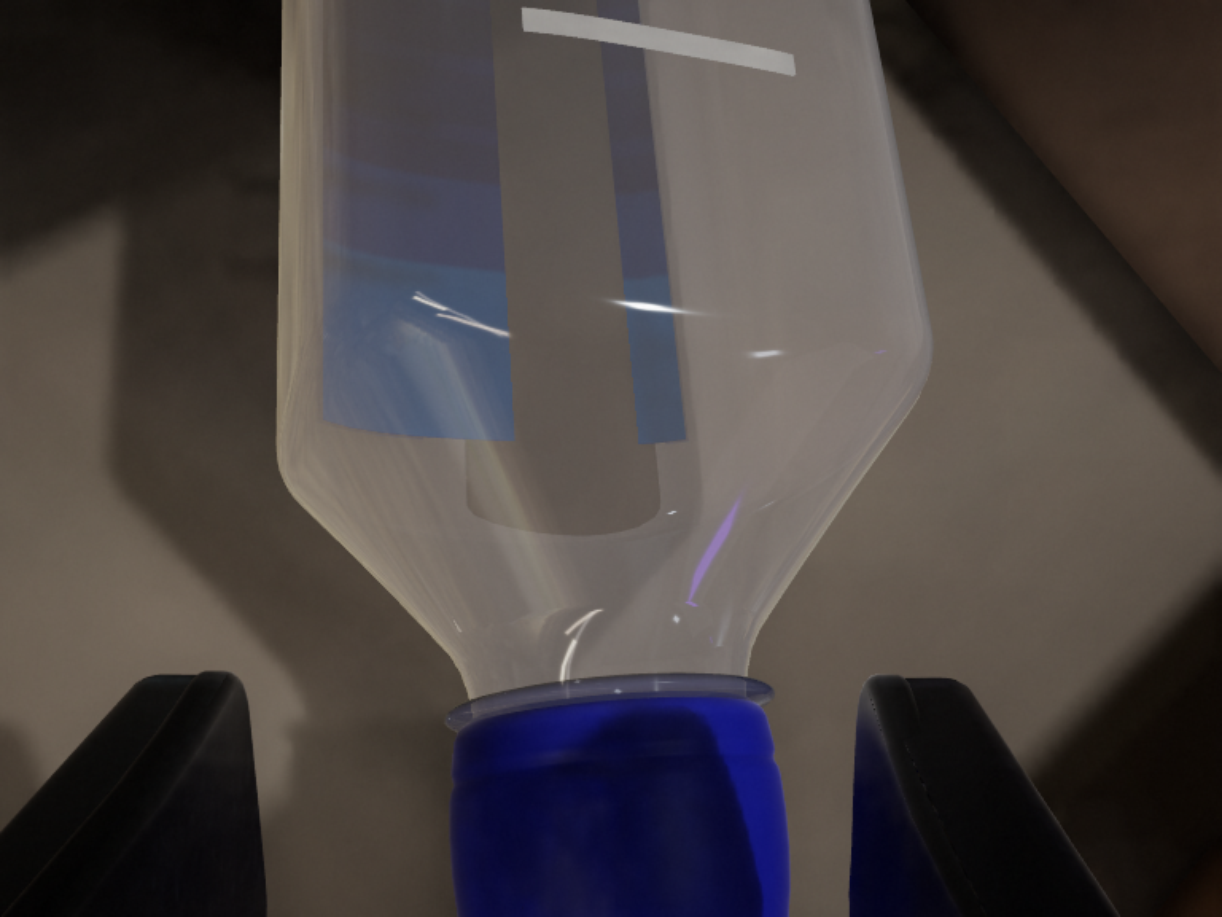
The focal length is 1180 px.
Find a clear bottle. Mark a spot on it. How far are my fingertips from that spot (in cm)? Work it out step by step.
Where the fingertips would meet: at (550, 799), depth ≈ 8.5 cm
Clear bottle: at (683, 330), depth ≈ 9.5 cm
Ahead = object depth − fingertip depth = 9.5 − 8.5 = 1.0 cm
Right of the fingertips ≈ 1.0 cm
Down from the fingertips ≈ -3.5 cm
Distance = √(ahead² + right² + down²) = √(1.0² + 1.0² + (-3.5)²) = 3.8 cm
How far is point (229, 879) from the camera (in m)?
0.078
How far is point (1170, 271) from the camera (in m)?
0.188
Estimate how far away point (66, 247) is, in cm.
14.6
